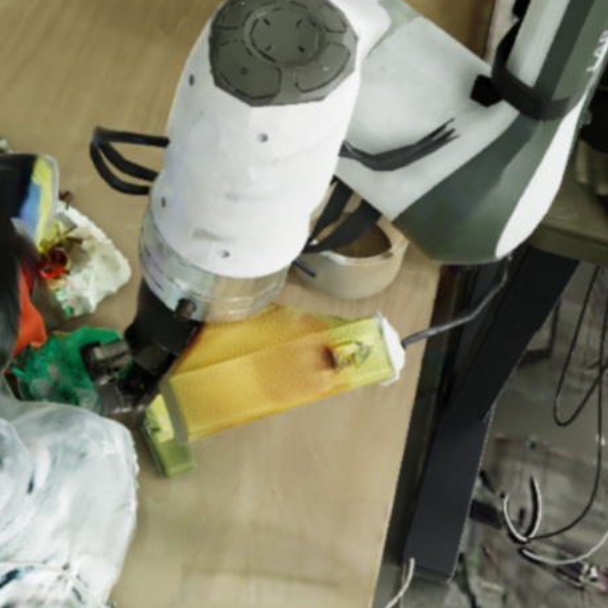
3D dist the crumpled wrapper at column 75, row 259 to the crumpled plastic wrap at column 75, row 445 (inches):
7.2
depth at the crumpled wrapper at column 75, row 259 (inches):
32.5
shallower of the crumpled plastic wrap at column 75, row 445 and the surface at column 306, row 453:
crumpled plastic wrap at column 75, row 445
